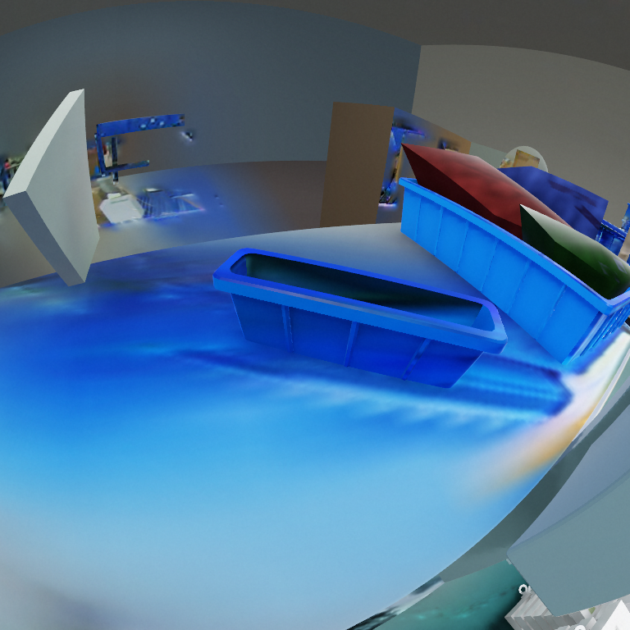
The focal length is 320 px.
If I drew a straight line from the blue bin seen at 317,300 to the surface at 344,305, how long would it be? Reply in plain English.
Measured in 3D, the distance from the blue bin seen at 317,300 to the surface at 344,305 is 1.2 cm.
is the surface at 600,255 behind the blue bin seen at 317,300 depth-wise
Yes.
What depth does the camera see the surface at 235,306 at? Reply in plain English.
The distance between the camera and the surface at 235,306 comes out to 15.8 cm.
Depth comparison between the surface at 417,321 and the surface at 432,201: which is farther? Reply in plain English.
Between the surface at 417,321 and the surface at 432,201, the object deeper in the scene is the surface at 432,201.
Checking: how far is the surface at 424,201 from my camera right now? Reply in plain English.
The surface at 424,201 sits 28.9 cm from the camera.
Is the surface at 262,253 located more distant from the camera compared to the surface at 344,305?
Yes.
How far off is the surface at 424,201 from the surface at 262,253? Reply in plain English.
Measured in 3D, the distance from the surface at 262,253 to the surface at 424,201 is 20.0 cm.
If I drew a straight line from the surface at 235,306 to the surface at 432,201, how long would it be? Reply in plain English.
The vector from the surface at 235,306 to the surface at 432,201 has a length of 22.0 cm.
